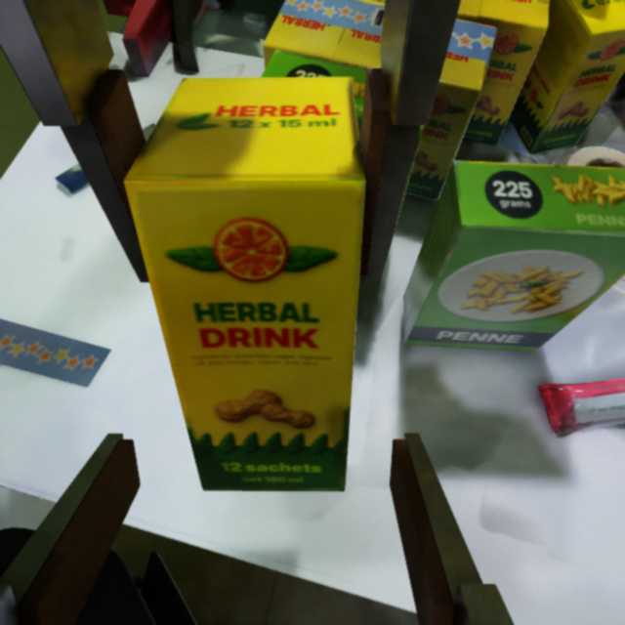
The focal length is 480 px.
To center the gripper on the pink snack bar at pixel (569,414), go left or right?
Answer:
The answer is right.
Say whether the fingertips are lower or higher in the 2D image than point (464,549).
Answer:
In the 2D image, the fingertips appear higher than point (464,549).
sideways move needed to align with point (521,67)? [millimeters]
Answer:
170 millimeters right, roughly.
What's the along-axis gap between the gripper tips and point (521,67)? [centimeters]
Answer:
Estimated 30.4 centimeters.
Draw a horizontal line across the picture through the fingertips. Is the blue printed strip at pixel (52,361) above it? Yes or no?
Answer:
Yes.
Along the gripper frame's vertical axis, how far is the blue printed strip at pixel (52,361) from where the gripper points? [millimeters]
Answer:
Move the gripper 77 millimeters down.
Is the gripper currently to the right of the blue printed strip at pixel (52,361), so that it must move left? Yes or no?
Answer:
Yes.
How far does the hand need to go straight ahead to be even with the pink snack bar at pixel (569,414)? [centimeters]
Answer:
Estimated 17.2 centimeters.
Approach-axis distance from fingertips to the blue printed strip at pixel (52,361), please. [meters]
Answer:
0.205 meters in the pointing direction.
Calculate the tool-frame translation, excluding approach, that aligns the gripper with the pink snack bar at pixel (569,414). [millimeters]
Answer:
The gripper should go 184 millimeters right and 99 millimeters down.
